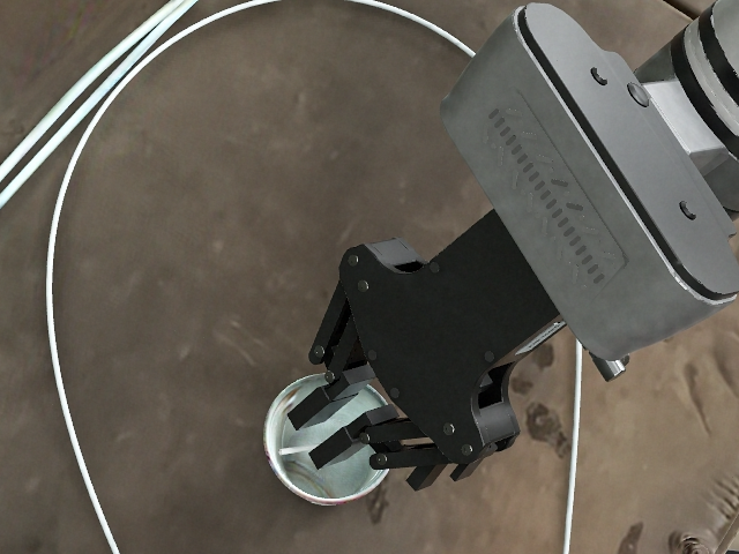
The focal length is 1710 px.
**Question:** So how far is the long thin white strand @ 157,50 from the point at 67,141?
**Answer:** 5.7 centimetres.

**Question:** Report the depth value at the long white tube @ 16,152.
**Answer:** 74.6 centimetres.

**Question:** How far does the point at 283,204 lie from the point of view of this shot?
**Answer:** 75.3 centimetres.

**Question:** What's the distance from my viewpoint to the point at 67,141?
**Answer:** 75.5 centimetres.

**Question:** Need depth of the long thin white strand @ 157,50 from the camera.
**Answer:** 75.8 centimetres.

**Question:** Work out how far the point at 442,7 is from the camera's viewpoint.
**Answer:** 78.7 centimetres.

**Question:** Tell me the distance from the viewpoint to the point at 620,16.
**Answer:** 79.1 centimetres.

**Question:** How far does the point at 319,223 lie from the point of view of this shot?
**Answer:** 75.1 centimetres.

